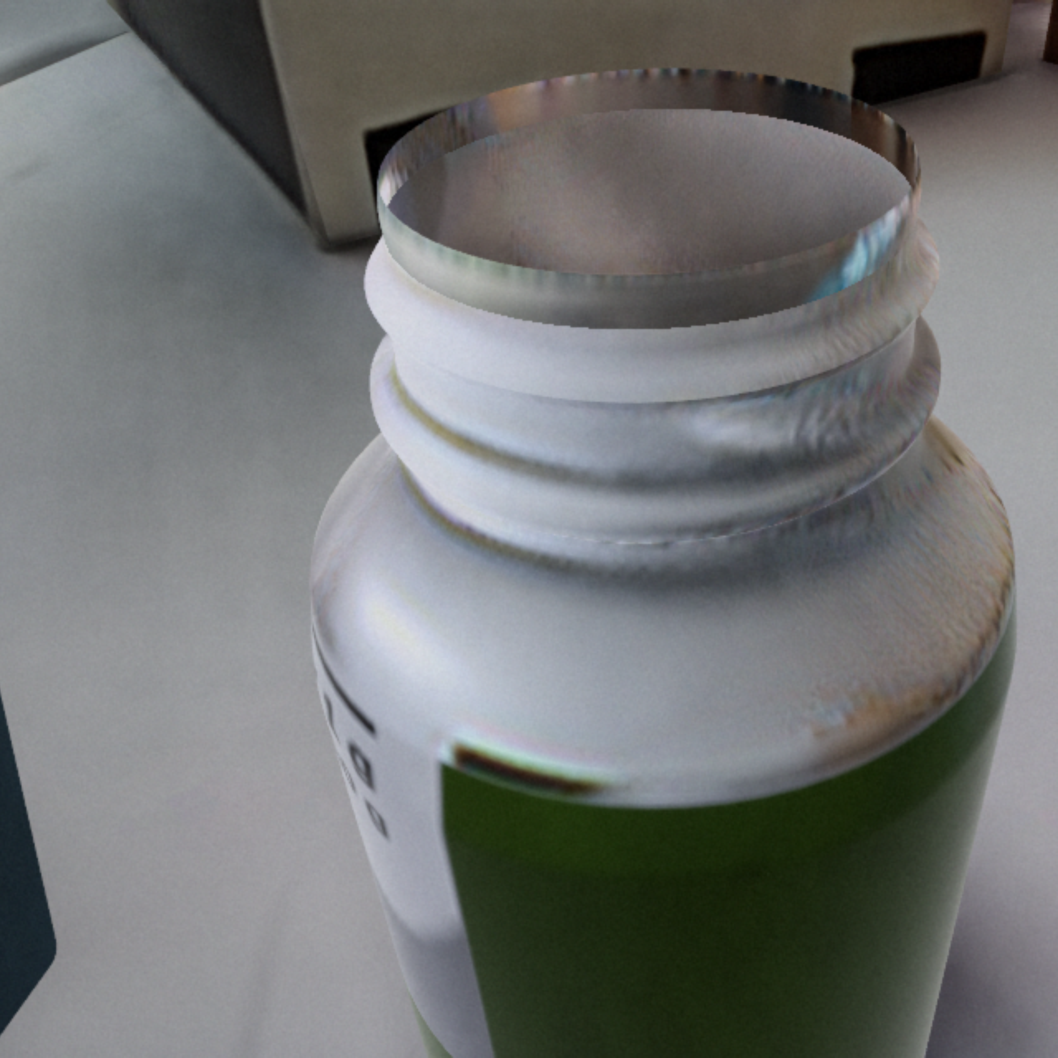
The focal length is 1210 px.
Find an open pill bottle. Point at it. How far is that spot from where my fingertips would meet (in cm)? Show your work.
Where the fingertips would meet: at (679, 738), depth ≈ 6.8 cm
Open pill bottle: at (569, 719), depth ≈ 6.6 cm
Ahead = object depth - fingertip depth = 6.6 - 6.8 = -0.2 cm
Right of the fingertips ≈ -0.6 cm
Down from the fingertips ≈ -0.1 cm
Distance = sqrt(ahead^2 + right^2 + down^2) = sqrt((-0.2)^2 + (-0.6)^2 + (-0.1)^2) = 0.6 cm
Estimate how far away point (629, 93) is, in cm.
8.1
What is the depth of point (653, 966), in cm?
7.4
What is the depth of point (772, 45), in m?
0.32
